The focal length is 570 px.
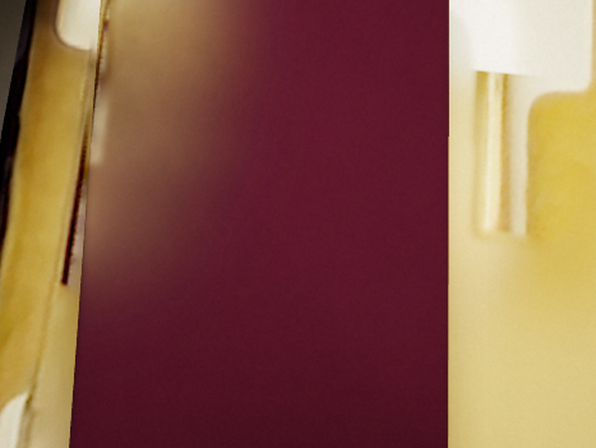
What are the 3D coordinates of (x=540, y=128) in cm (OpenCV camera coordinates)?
(5.4, -2.1, 12.8)

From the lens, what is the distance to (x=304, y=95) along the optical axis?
0.374 ft

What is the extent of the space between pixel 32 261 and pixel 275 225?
5.1 cm

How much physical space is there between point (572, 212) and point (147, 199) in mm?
91

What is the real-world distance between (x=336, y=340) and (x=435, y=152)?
42 mm

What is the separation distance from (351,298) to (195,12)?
0.214 feet

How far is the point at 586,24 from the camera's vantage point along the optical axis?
13.1 cm

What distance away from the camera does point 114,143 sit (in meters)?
0.110

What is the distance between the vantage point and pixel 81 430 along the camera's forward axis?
0.345 ft

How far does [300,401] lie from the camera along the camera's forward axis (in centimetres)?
10.8

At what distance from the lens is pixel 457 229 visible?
0.124 meters

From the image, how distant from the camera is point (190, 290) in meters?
0.109

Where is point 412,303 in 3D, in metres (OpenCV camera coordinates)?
(0.022, 0.015, 0.112)

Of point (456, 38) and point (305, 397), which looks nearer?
point (305, 397)

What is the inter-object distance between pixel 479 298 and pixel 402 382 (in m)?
0.027

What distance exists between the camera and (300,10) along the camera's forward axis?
0.379ft

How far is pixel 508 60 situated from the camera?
12.9cm

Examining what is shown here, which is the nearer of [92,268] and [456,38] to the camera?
[92,268]

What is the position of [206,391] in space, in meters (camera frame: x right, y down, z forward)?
(-0.017, 0.032, 0.107)

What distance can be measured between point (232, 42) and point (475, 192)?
6.1 centimetres
